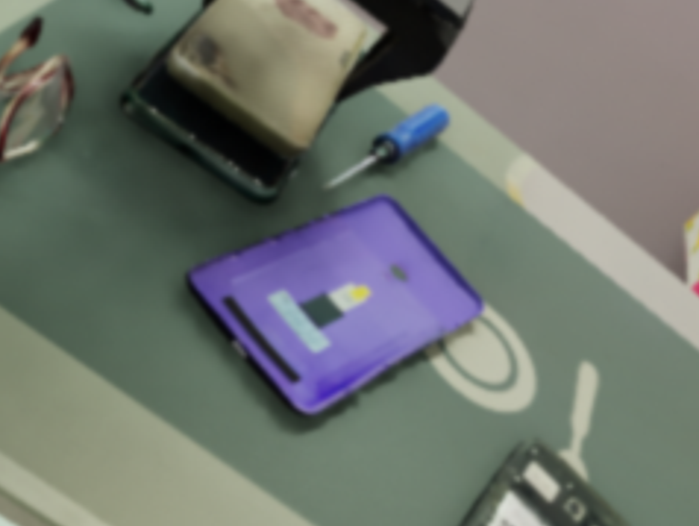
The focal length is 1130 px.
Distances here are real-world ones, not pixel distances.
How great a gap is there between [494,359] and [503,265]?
2.94 inches

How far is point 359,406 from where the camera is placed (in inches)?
17.56

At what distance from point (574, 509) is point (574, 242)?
0.213 metres

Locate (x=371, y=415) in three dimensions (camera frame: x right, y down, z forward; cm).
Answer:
(0.9, 6.0, 44.7)

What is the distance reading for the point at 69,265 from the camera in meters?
0.409

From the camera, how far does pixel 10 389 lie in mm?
362

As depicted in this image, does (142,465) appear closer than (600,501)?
Yes

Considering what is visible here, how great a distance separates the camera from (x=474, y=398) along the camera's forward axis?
49.2 centimetres

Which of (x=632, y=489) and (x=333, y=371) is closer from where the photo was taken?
(x=333, y=371)

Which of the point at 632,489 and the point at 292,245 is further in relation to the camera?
the point at 632,489

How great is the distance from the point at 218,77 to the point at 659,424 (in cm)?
27.9

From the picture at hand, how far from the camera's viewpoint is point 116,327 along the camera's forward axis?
402 mm

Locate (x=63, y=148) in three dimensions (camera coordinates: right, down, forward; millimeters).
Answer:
(-108, -44, 447)

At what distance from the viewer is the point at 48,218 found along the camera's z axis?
1.373 ft

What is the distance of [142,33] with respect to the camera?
52.8 cm

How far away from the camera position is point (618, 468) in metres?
0.520

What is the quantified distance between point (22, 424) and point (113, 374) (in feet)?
0.131
